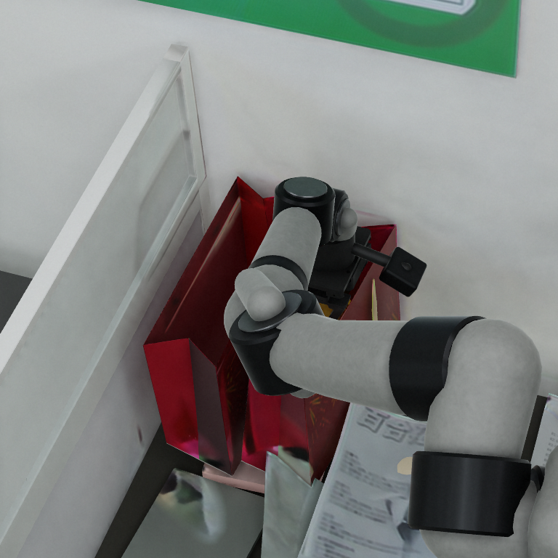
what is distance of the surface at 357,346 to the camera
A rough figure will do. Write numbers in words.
Five feet
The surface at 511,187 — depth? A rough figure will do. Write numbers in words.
Seven feet
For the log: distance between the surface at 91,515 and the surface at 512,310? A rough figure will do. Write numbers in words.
Two feet
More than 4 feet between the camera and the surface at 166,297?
Yes
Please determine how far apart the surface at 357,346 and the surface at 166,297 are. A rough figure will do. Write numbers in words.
Two feet
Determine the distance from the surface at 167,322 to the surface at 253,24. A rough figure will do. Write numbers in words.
One foot
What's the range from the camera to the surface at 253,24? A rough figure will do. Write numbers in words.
Seven feet
